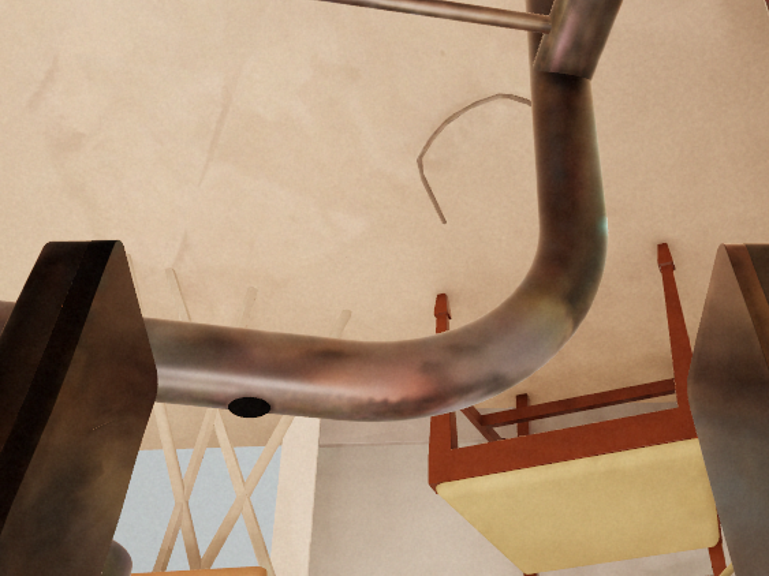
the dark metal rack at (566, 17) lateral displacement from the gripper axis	0.029 m to the right
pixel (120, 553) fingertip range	0.176 m
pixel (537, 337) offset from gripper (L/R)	0.020 m to the right
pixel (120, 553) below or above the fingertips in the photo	below
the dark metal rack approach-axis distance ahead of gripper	0.124 m
